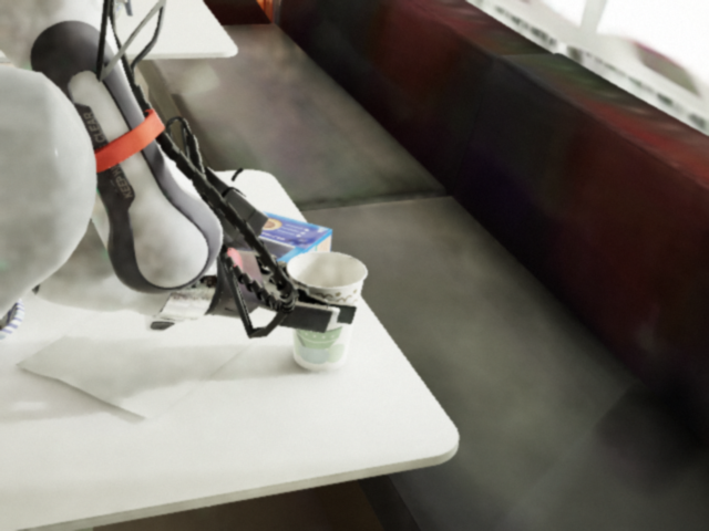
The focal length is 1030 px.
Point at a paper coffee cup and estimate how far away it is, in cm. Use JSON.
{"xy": [336, 273], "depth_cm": 117.9}
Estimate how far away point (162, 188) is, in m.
0.85
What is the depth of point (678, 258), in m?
1.59
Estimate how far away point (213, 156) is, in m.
2.39
